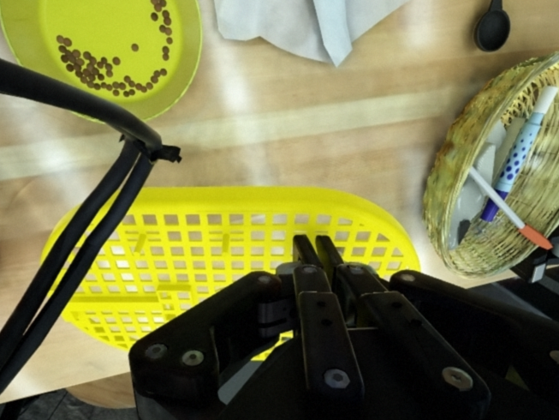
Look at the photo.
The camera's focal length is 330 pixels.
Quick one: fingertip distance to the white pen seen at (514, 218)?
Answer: 32.3 centimeters.
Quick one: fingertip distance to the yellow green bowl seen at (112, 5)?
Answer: 22.5 centimeters.
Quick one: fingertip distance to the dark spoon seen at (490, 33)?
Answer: 30.9 centimeters.
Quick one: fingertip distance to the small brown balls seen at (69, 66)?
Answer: 22.3 centimeters.
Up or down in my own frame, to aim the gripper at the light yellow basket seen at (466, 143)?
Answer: Up.
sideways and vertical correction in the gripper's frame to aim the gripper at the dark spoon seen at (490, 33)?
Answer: 19.3 centimeters right / 13.5 centimeters up.
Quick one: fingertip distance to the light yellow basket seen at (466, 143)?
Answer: 23.8 centimeters.
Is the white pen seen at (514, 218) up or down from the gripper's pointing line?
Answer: Down.
